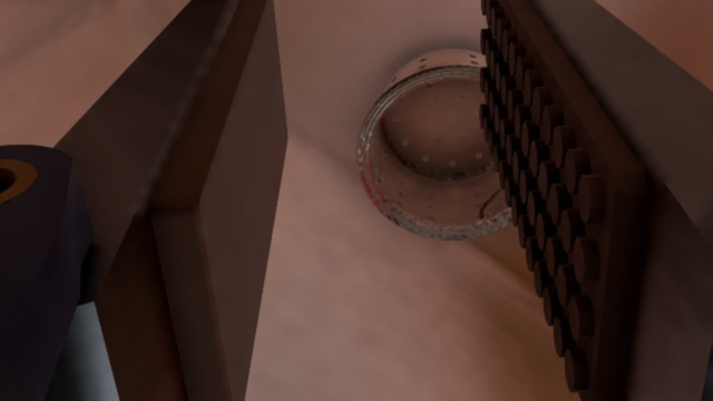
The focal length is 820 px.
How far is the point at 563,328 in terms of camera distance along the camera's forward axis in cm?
6.3

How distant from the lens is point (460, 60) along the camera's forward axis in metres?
0.333

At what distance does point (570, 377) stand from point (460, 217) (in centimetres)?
29.5

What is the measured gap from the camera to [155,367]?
0.164 ft

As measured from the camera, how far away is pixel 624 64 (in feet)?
0.211

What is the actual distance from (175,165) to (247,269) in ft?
0.052

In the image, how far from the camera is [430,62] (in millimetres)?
335

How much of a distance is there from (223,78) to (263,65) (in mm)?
16

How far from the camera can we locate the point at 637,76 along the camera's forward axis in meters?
0.062

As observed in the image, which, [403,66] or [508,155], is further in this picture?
[403,66]

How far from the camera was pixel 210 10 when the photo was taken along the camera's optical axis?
3.34 inches

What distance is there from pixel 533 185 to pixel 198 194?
34mm

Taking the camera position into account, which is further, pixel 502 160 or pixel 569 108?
pixel 502 160

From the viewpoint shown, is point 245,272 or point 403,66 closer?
point 245,272

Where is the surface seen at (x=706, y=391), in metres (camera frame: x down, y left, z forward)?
(0.010, -0.018, 0.043)

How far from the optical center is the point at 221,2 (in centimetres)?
8.7

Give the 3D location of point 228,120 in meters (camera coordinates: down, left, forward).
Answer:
(-0.006, 0.010, 0.063)
